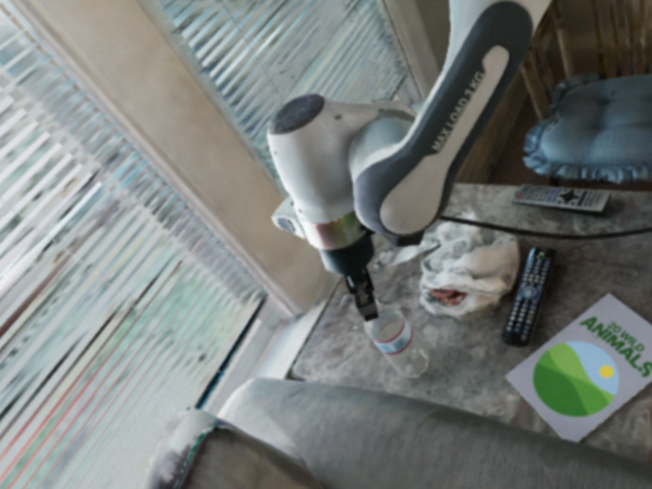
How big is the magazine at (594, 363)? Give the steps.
Real size ~ 22.8 cm
Endpoints: (537, 412), (646, 321)
Apparent size = sqrt((646 - 537)**2 + (412 - 321)**2) = 142 px
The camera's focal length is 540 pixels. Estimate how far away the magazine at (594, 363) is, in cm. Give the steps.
Distance = focal length * real size / apparent size = 540 * 22.8 / 142 = 86.7 cm
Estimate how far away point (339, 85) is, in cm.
124.1
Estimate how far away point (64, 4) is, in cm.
71.3
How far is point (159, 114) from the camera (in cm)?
84.6
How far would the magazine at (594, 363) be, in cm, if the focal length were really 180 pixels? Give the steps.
Distance = focal length * real size / apparent size = 180 * 22.8 / 142 = 28.9 cm
